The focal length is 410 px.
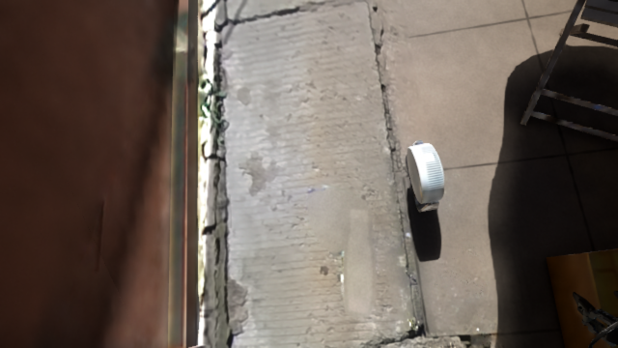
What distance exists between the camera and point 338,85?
144.5 cm

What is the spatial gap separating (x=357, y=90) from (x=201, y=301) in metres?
0.872

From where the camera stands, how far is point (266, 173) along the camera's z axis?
140.3 centimetres

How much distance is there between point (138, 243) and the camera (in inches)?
44.31

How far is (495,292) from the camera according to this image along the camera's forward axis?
1.192 meters

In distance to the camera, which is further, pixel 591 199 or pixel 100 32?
pixel 591 199

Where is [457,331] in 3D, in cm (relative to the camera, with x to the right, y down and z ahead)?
(43.0, 45.6, 118.5)

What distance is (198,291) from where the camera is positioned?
129.7 cm

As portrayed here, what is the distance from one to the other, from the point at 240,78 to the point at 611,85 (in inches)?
48.74

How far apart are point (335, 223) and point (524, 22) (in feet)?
3.122

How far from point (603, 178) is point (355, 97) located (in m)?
0.800

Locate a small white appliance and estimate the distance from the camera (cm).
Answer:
[431, 174], 110.2 cm

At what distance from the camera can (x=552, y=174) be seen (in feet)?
4.114

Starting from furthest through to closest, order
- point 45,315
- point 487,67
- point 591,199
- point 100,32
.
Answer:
point 487,67
point 591,199
point 100,32
point 45,315

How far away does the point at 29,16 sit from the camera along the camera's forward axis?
86.7 cm

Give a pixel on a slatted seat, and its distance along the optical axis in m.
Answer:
(598, 11), 1.064 m

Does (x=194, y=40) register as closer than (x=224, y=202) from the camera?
No

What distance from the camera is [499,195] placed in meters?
1.261

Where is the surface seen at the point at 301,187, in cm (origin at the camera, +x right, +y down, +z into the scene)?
(-2.4, 4.4, 136.7)
